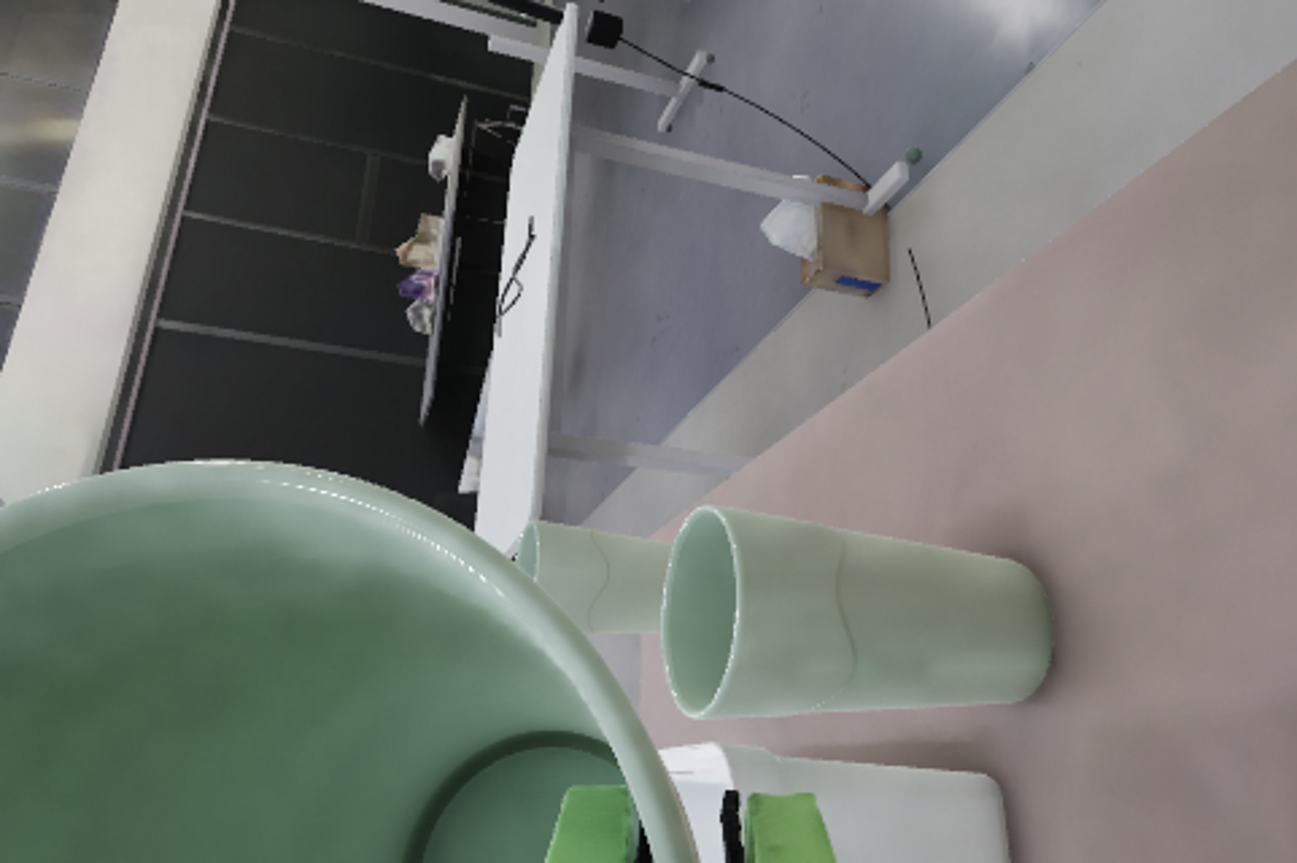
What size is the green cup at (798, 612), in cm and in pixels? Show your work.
True size ≈ 17.6 cm
Edge pixels: (660, 612), (1051, 612)
Apparent size = 1051 - 660 = 391 px
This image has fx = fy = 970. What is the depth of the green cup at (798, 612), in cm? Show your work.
Distance = focal length · true size / apparent size = 970 · 17.6 / 391 = 43.7 cm
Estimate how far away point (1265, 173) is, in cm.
36.5
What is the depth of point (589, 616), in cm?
73.5
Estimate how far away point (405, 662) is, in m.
0.15
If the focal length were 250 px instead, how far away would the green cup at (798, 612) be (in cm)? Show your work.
Distance = focal length · true size / apparent size = 250 · 17.6 / 391 = 11.3 cm
